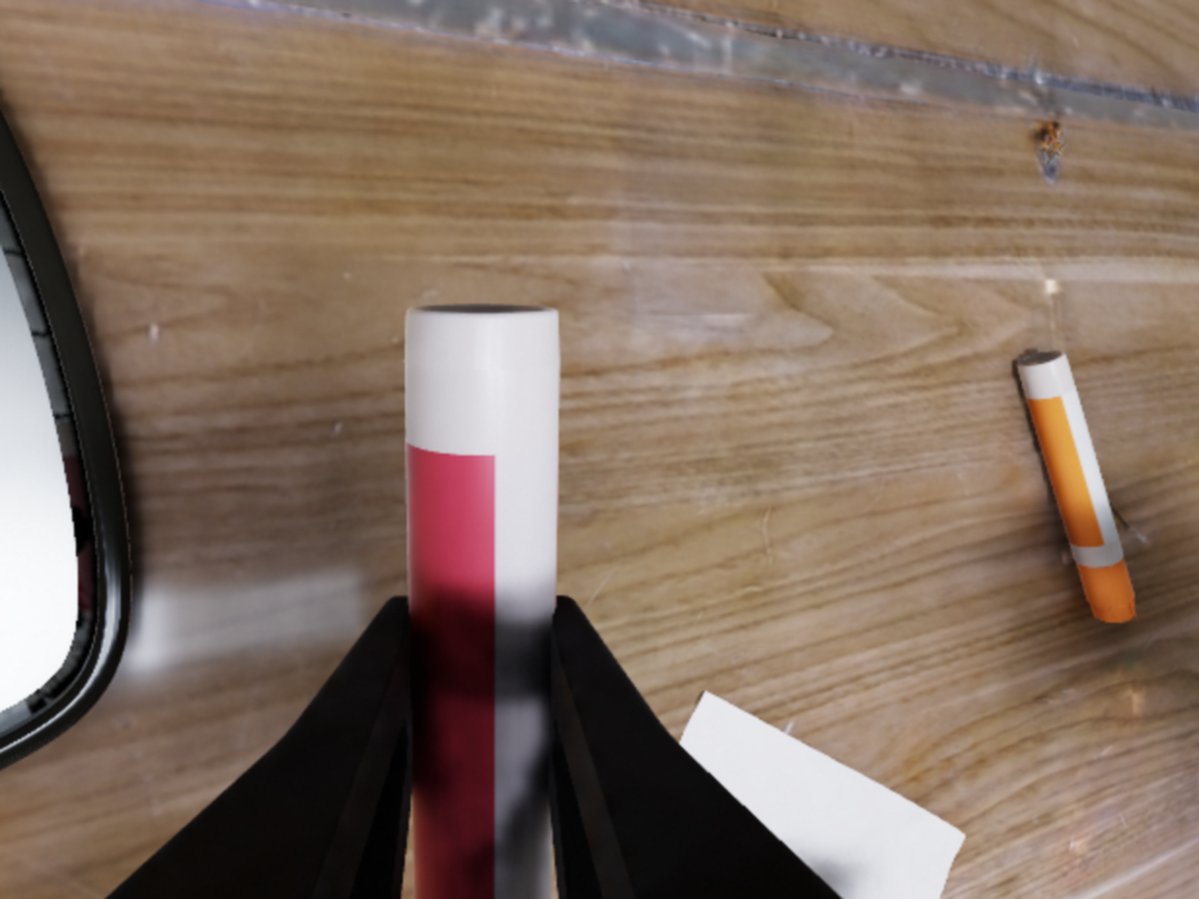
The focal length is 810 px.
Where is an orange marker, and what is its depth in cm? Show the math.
Position in the image: (1061, 432)
Opposite edges: (1039, 352), (1100, 565)
Apparent size = √((1100 − 1039)² + (565 − 352)²) = 222 px
Real size ≈ 9.6 cm
Distance from the camera = focal length × real size / apparent size = 810 × 9.6 / 222 = 35.0 cm
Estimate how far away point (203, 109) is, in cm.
21.1
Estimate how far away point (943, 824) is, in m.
0.322
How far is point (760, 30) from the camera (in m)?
0.294
